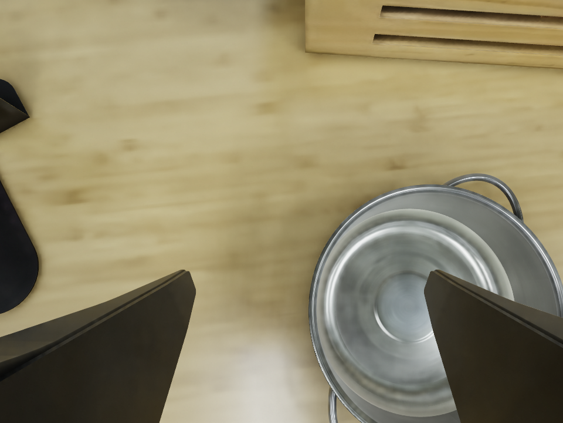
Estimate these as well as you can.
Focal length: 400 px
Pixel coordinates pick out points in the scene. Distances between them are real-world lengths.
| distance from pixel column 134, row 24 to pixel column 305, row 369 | 25.3 cm |
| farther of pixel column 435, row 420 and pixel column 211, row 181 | Pixel column 211, row 181 |
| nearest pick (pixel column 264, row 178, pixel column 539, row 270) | Pixel column 539, row 270 |
